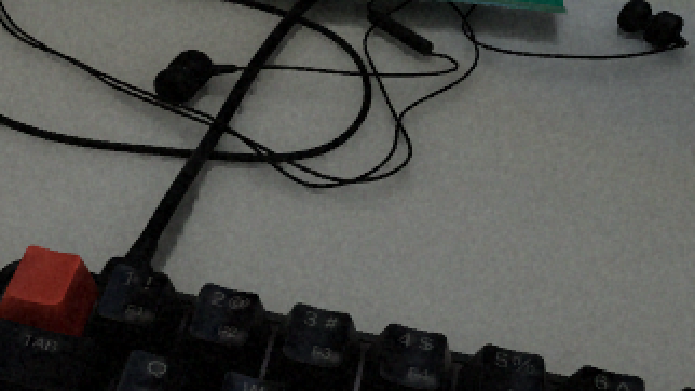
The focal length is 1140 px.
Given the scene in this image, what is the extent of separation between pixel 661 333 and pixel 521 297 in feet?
0.116

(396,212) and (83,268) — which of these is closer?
(83,268)

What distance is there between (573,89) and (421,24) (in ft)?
0.196

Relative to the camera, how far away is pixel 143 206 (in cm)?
31.2

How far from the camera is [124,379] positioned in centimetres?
21.4

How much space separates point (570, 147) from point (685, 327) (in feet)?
0.259

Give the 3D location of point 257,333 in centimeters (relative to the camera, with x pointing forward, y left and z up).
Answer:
(22.9, 1.8, -2.8)

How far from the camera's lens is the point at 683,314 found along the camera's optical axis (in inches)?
12.07

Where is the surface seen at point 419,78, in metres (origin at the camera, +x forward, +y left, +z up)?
(0.385, -0.024, 0.039)

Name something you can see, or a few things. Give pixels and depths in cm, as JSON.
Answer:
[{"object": "black keyboard cable", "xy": [143, 251], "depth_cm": 26.7}, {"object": "black wired accessory", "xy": [642, 16], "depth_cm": 41.9}]

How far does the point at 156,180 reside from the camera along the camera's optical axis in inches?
12.69

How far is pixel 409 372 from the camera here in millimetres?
223

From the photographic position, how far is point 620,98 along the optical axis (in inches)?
15.36

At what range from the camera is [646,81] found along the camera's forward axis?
401 mm

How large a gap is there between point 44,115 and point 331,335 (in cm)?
15.4

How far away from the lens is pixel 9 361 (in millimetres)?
214
